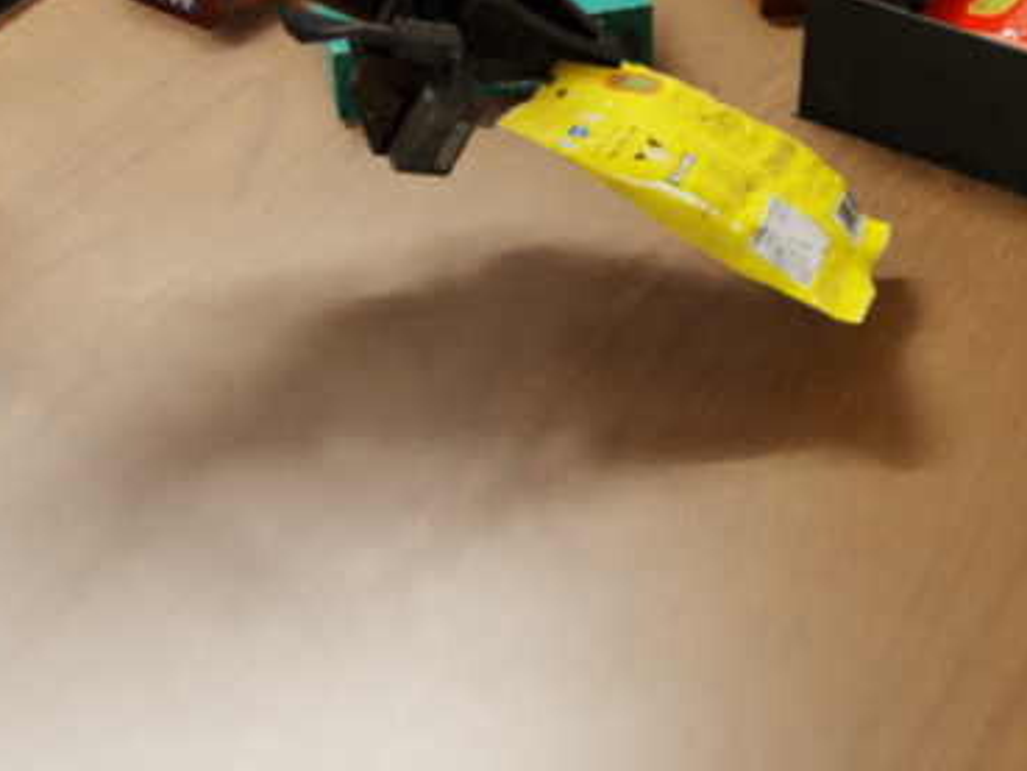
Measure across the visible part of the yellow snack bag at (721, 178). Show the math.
Real size ~ 16.1 cm
Edges: (548, 75), (873, 269)
Size in pixels = sqrt((873 - 548)**2 + (269 - 75)**2) = 378 px
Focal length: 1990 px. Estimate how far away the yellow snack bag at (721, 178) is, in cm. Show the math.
Distance = focal length * real size / size in pixels = 1990 * 16.1 / 378 = 84.8 cm
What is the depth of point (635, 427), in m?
0.814
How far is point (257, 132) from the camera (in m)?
0.974
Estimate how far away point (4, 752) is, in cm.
67.8
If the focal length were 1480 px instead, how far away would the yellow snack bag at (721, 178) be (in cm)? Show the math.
Distance = focal length * real size / size in pixels = 1480 * 16.1 / 378 = 63.0 cm
